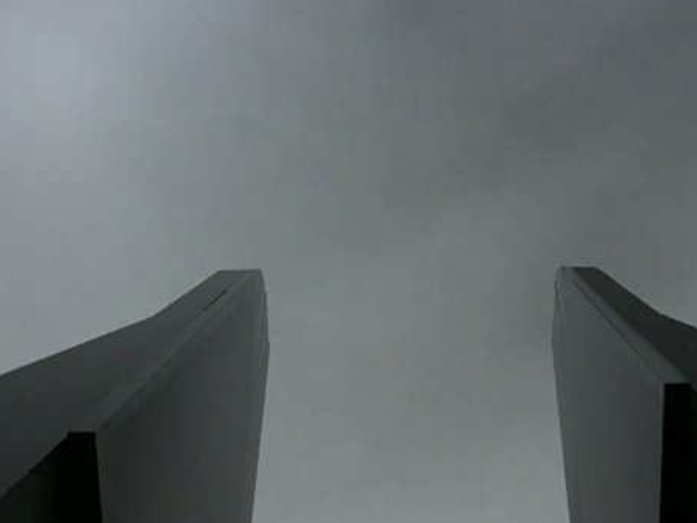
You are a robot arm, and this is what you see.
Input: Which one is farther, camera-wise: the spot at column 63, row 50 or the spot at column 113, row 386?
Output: the spot at column 63, row 50
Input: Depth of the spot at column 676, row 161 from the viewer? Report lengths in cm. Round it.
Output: 19 cm
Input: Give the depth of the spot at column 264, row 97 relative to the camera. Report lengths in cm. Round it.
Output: 19 cm
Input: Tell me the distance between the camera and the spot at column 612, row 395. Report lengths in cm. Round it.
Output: 10 cm
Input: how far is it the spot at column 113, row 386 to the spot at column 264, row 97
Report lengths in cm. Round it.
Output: 11 cm
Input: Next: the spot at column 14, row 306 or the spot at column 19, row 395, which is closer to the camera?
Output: the spot at column 19, row 395
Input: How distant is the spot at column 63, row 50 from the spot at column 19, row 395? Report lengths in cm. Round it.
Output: 12 cm
